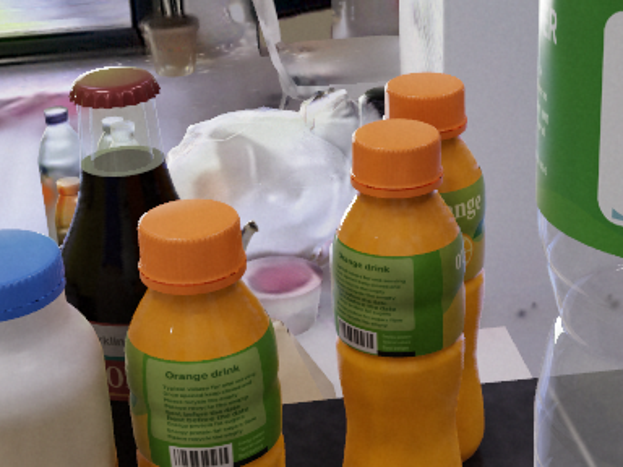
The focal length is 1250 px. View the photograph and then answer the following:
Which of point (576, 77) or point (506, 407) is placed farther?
point (506, 407)

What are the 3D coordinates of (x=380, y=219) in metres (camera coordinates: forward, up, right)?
(0.425, 0.005, 0.023)

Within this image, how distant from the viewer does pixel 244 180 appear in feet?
5.115

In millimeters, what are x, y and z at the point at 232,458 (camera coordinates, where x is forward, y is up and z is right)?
(380, -68, -24)

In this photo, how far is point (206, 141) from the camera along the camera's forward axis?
158.8 cm

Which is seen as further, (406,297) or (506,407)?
(506,407)

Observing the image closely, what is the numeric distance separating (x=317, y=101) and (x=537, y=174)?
1.376 m

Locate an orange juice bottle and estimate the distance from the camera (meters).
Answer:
[414, 284], 0.425 meters

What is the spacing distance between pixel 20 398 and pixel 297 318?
1.144m

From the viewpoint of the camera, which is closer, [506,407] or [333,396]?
[506,407]

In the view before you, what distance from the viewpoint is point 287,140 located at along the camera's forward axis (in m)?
1.571

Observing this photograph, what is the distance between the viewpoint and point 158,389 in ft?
1.219

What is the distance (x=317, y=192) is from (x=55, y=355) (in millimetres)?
1195

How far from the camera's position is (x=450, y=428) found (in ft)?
1.523

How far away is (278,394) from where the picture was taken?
1.283 ft

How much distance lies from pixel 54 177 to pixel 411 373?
1226 mm

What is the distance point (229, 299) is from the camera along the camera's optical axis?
1.220 ft

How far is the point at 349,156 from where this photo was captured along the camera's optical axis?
159.6 cm
